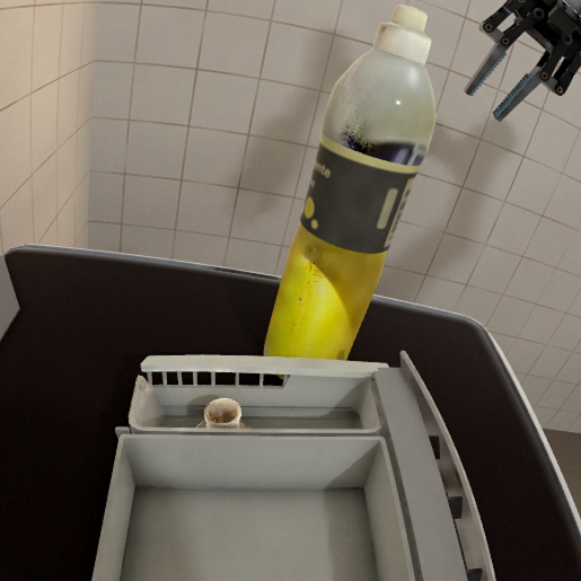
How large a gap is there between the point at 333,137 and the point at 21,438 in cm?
23.2

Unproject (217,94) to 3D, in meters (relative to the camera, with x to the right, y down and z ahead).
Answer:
(-0.166, -0.496, 1.179)

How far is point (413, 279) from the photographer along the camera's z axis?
153.1cm

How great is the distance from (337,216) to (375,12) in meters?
1.075

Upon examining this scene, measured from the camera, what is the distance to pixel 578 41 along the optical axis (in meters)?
0.394

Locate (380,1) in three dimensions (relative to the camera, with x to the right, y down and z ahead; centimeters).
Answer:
(23.6, -71.4, 108.3)

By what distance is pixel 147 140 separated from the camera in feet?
4.004

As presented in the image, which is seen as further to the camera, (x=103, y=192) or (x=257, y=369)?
(x=103, y=192)

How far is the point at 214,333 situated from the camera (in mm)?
356

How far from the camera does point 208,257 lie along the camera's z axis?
142.8cm

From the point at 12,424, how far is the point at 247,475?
0.457 feet

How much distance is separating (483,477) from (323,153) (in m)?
0.226

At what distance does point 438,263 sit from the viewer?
1.506m

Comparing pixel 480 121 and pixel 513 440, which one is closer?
pixel 513 440

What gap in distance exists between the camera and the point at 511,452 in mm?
329

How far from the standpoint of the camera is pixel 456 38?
3.742 feet

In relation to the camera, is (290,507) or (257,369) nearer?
(290,507)

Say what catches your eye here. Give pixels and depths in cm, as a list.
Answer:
- yellow detergent bottle (345, 255): 27.4 cm
